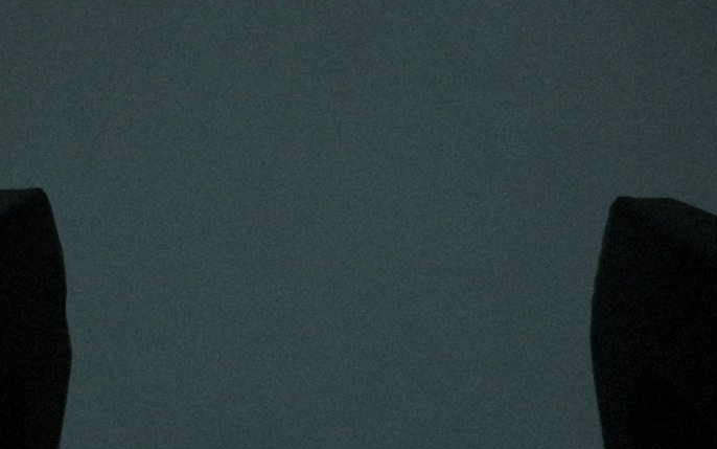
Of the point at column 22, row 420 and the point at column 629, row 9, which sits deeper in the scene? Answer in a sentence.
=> The point at column 629, row 9 is further away.
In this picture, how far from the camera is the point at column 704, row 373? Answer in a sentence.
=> It's about 6.5 centimeters away.
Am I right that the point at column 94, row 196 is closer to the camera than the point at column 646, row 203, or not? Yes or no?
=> No.
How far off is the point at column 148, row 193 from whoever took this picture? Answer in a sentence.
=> It's roughly 37.5 centimeters from the lens.
